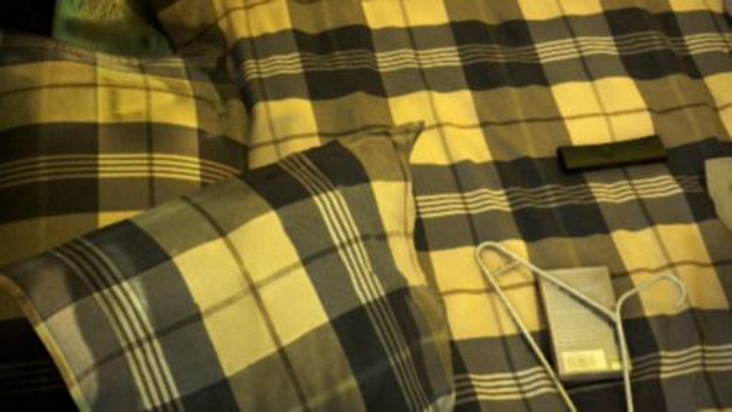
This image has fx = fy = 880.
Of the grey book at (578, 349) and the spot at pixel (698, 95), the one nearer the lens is the grey book at (578, 349).
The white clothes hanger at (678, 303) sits 1.3m from the camera.
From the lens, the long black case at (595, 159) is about 1.5m away.
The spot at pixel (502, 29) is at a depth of 1.6m.
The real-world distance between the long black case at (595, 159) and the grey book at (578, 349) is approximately 0.4m.
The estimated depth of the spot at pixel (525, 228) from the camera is 1.4m.
